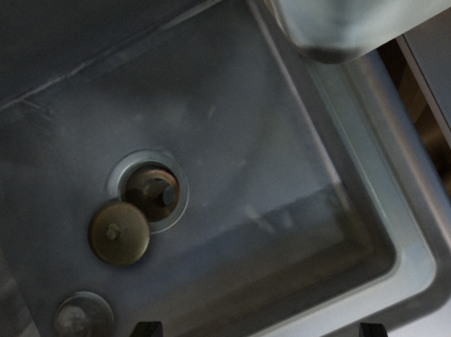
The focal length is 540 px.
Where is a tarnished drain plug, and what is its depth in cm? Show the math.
Pixel: (124, 246)
Opposite edges: (96, 211), (141, 256)
Size in the image = √((141 - 96)² + (256 - 211)²) = 64 px
Physical size ≈ 8.5 cm
Distance from the camera = focal length × physical size / size in the image = 540 × 8.5 / 64 = 71.7 cm
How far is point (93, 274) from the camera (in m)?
0.72
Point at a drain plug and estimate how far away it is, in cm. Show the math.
Pixel: (92, 332)
Opposite edges: (53, 322), (114, 322)
Size in the image = 114 - 53 = 61 px
Physical size ≈ 8.3 cm
Distance from the camera = focal length × physical size / size in the image = 540 × 8.3 / 61 = 73.5 cm
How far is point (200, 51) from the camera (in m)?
0.70
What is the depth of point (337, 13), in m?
0.19
